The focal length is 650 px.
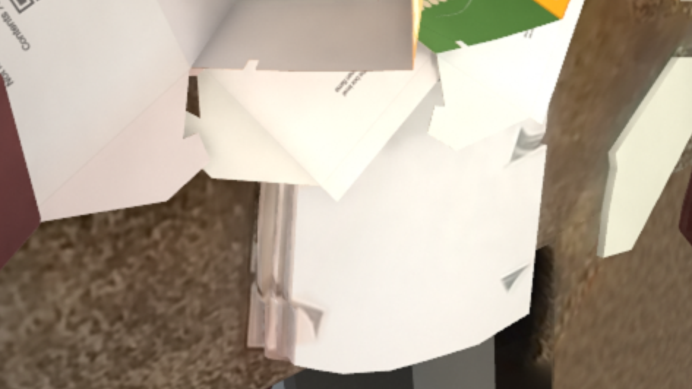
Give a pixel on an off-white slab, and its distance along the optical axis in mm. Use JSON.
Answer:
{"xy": [686, 101], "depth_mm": 819}

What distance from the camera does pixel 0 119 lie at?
7.7cm

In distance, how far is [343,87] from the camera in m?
0.408

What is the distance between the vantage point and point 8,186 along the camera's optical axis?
79 mm

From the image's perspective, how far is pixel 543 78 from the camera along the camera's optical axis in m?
0.496

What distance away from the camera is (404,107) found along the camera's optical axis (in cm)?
42.8

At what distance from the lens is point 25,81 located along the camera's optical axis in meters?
0.254

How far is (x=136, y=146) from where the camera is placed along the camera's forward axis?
309 millimetres

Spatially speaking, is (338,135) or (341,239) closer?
(338,135)

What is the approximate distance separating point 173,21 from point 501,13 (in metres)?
0.171

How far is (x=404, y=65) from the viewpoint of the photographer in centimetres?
28.1

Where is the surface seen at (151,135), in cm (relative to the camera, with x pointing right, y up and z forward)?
(-9.4, 2.9, 31.4)

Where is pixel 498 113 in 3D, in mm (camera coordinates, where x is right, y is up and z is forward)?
(112, 60, 472)

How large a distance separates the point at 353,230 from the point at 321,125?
0.378 ft

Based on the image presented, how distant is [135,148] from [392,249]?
0.858ft

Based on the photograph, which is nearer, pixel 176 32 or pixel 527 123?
pixel 176 32

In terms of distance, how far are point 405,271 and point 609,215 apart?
0.352 metres

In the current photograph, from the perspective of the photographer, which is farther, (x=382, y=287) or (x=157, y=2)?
(x=382, y=287)
